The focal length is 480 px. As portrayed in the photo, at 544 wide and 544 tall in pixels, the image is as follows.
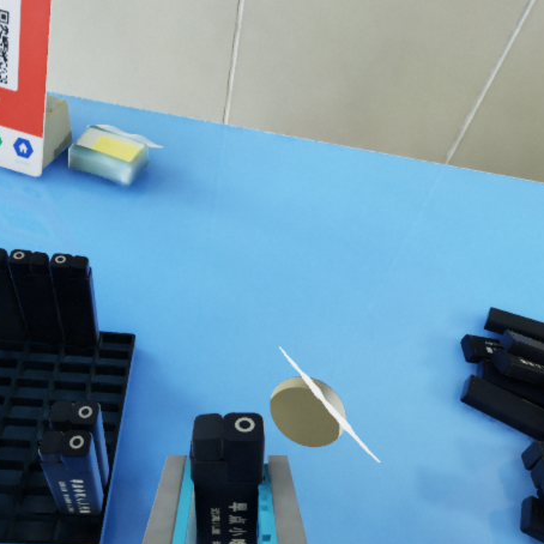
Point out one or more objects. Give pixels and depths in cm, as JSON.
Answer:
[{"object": "black lighter", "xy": [496, 403], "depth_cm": 32.1}]

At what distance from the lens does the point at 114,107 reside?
0.519m

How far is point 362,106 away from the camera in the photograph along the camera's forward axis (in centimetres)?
82.9

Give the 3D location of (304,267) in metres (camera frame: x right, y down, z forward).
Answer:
(0.026, -0.003, 0.396)

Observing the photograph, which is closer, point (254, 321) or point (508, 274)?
point (254, 321)

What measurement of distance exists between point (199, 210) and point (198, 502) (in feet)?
1.045

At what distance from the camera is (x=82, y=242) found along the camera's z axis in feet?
1.205

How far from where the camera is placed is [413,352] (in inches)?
13.98

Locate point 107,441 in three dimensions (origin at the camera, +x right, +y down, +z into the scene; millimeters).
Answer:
(-93, 95, 260)

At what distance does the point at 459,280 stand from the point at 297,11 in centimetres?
51.8

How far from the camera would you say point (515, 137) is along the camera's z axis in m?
0.856

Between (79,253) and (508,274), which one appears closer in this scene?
(79,253)

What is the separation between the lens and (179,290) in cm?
35.2

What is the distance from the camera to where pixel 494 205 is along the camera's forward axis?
0.519 m

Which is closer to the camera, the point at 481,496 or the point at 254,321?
the point at 481,496

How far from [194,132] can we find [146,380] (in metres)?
0.308

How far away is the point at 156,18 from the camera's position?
745mm

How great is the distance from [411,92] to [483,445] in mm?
646
